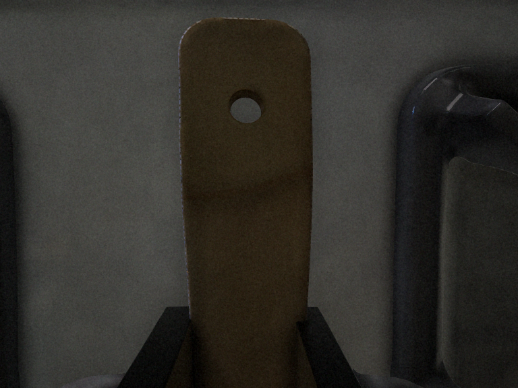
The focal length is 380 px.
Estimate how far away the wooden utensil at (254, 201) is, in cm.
7.8
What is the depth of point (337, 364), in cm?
6.3
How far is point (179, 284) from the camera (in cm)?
14.0
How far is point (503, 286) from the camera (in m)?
0.170
